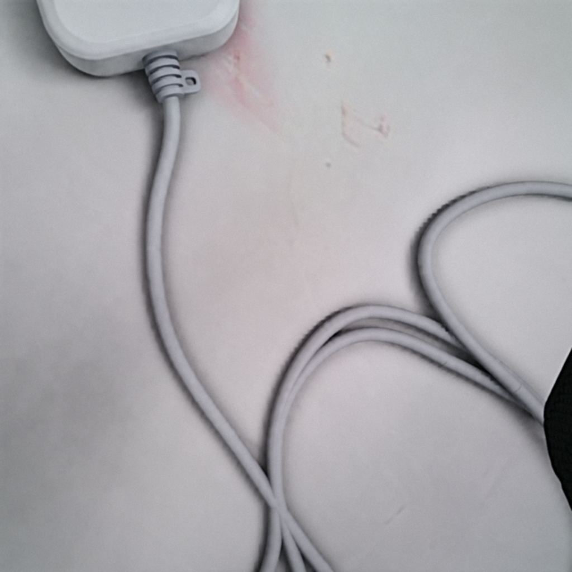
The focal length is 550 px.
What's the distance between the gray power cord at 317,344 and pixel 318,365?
0.010 m
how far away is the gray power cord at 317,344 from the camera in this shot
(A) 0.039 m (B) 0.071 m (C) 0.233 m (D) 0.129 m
C
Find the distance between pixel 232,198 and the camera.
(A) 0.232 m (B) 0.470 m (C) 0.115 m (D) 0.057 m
A
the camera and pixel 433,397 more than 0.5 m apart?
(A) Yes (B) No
B
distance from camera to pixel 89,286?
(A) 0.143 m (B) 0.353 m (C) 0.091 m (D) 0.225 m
D
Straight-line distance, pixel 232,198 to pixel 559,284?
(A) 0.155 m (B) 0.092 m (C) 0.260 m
A
